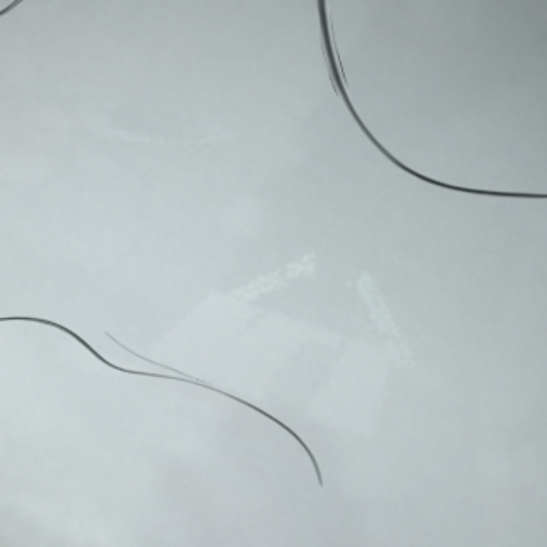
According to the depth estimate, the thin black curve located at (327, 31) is 5.8 inches from the camera.
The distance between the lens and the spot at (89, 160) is 7.3 inches.
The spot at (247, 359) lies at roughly 7.9 inches from the camera.
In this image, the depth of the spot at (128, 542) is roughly 11.0 inches.
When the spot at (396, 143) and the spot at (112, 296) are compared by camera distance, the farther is the spot at (112, 296).
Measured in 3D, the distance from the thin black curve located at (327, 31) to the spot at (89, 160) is 4.2 inches.
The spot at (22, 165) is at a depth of 7.7 inches.
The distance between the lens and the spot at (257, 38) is 6.1 inches.
